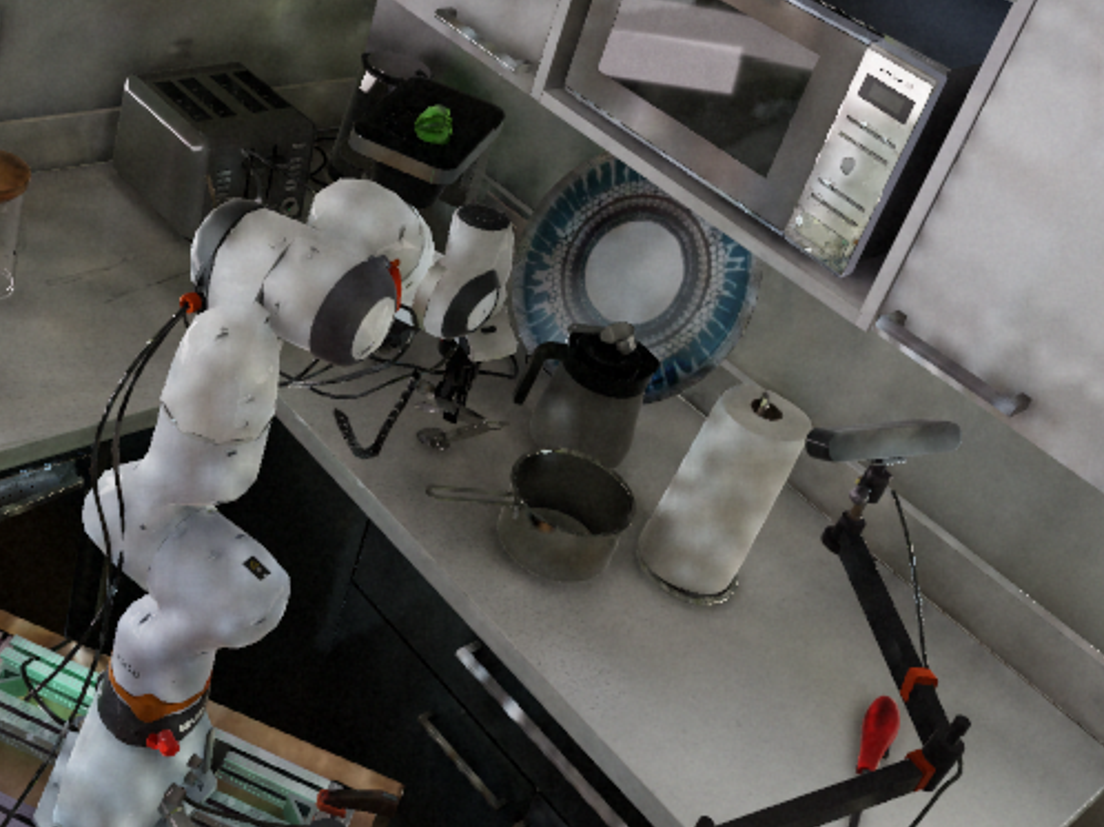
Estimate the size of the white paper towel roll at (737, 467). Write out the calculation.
Real size ≈ 29.6 cm
Edge pixels: (671, 582), (780, 394)
Apparent size = √((780 - 671)² + (582 - 394)²) = 217 px
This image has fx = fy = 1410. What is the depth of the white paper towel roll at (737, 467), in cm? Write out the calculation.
Distance = focal length × real size / apparent size = 1410 × 29.6 / 217 = 192.3 cm
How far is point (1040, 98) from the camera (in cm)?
141.1
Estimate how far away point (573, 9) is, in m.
1.877
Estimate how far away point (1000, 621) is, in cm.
193.9
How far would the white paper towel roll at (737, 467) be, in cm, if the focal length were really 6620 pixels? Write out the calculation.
Distance = focal length × real size / apparent size = 6620 × 29.6 / 217 = 903.0 cm
